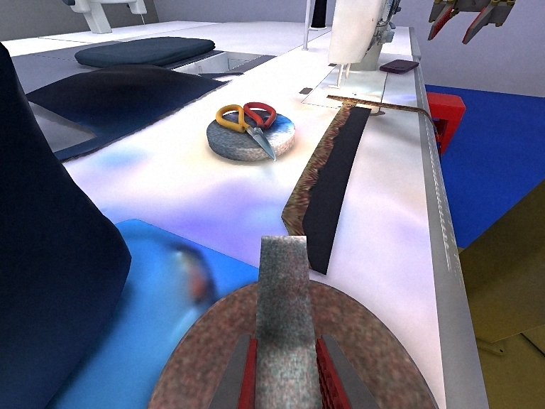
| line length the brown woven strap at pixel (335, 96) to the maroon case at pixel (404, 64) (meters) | 0.413 |
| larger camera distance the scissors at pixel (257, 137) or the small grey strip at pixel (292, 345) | scissors |
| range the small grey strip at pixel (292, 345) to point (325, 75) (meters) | 0.767 |
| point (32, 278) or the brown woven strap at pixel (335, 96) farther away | brown woven strap at pixel (335, 96) |
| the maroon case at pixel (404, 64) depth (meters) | 0.725 |
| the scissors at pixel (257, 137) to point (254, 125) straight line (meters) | 0.059 |
